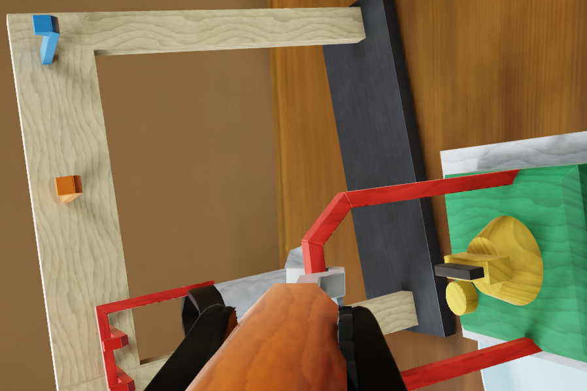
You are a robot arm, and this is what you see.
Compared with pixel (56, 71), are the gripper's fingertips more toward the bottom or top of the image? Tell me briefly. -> The gripper's fingertips are closer to the bottom edge than pixel (56, 71).
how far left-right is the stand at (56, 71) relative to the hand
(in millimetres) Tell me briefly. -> Looks like 157 mm left.
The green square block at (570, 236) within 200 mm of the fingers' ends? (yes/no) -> yes
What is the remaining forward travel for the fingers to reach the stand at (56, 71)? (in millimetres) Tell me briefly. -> About 274 mm, forward only.
